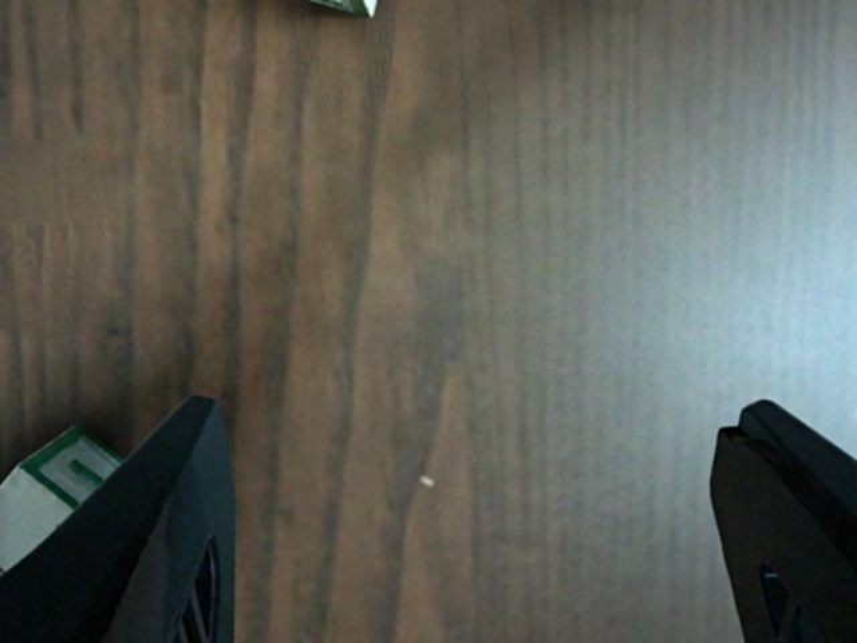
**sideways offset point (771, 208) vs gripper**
6.3 cm right

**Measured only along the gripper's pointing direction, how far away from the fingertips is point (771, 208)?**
Around 9.4 cm

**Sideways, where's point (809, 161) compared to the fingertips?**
7.0 cm right

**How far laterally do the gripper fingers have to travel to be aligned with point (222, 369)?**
5.0 cm left

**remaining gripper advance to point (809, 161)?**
Around 9.9 cm

